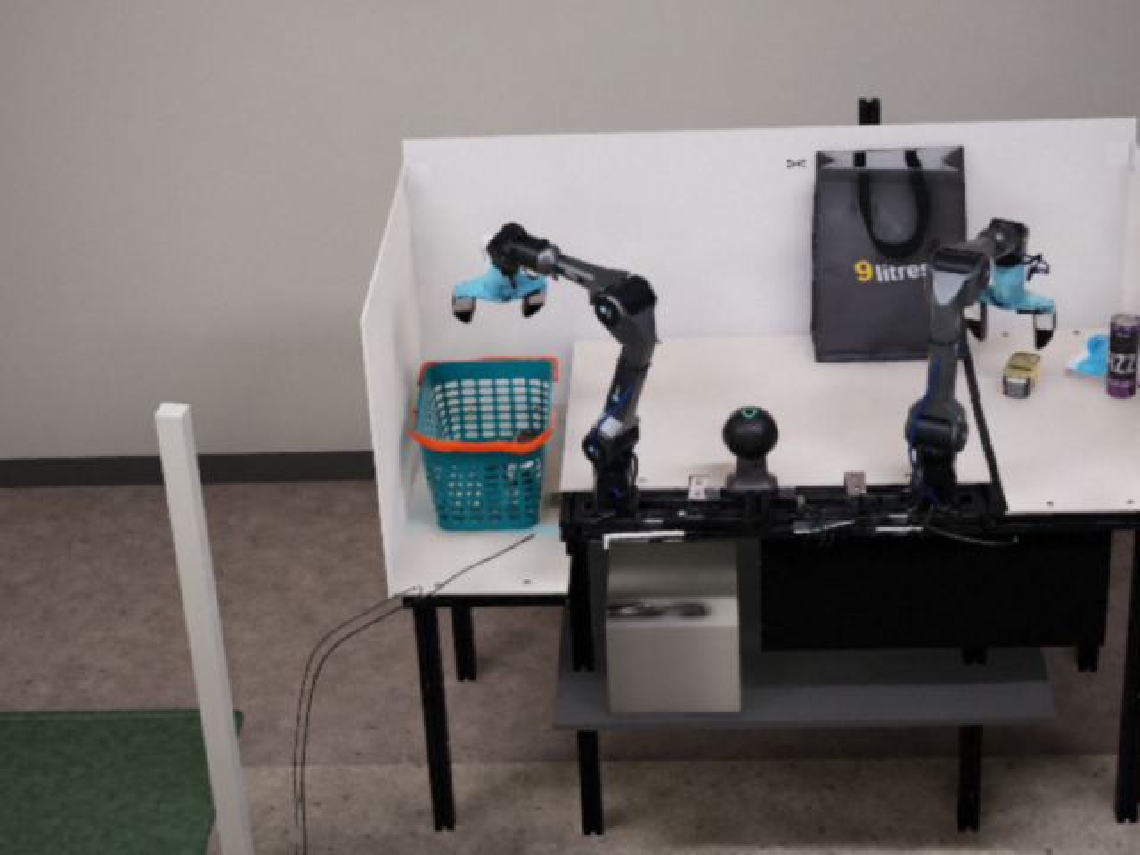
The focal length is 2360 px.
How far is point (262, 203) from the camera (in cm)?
560.7
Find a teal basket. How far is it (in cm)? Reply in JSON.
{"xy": [437, 449], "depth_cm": 431.9}
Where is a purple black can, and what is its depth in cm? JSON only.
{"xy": [1123, 364], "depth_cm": 441.8}
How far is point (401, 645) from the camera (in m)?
5.29
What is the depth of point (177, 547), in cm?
396.4
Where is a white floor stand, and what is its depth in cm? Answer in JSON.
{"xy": [236, 832], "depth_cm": 424.3}
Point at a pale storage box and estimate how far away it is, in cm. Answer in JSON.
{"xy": [661, 606], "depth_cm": 429.4}
